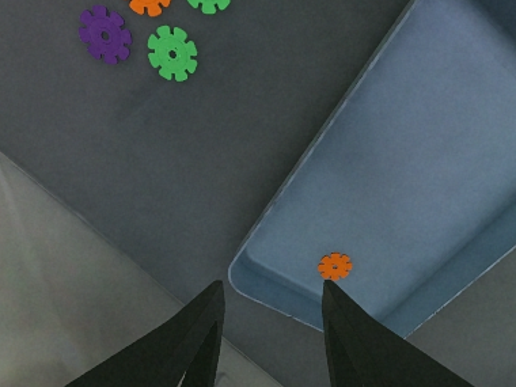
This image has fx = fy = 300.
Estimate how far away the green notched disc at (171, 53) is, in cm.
19.8
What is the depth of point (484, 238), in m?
0.259
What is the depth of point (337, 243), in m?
0.274
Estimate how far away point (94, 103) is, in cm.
21.3
